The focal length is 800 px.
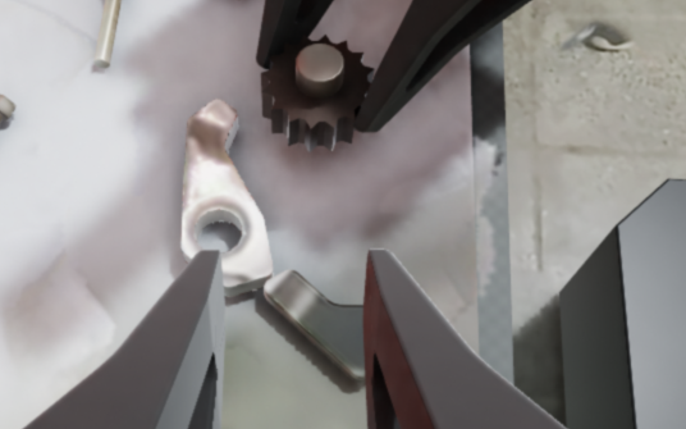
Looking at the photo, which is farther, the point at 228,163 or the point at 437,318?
the point at 228,163

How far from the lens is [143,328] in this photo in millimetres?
86

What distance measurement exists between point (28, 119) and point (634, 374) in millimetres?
700

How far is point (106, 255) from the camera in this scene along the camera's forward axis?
23.3 centimetres

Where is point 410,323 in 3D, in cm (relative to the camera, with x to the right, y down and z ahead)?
(0.7, 1.2, 8.9)

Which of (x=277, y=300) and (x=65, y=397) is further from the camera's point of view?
(x=277, y=300)

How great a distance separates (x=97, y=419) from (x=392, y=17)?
227 mm

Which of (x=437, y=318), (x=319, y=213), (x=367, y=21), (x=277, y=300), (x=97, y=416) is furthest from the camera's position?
(x=367, y=21)

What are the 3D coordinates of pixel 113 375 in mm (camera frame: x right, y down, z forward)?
(-22, 15, 75)

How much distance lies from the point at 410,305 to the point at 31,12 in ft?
0.74

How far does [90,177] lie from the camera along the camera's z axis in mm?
244

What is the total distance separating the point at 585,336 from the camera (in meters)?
0.94

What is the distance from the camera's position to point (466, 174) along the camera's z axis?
0.25 meters

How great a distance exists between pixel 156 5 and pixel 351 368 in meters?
0.14

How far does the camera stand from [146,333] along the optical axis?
0.277 feet

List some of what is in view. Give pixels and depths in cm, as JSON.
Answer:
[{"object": "metal pin", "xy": [328, 72], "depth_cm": 21.1}]

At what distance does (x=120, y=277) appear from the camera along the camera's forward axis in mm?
230

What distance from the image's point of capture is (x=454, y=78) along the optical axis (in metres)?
0.27
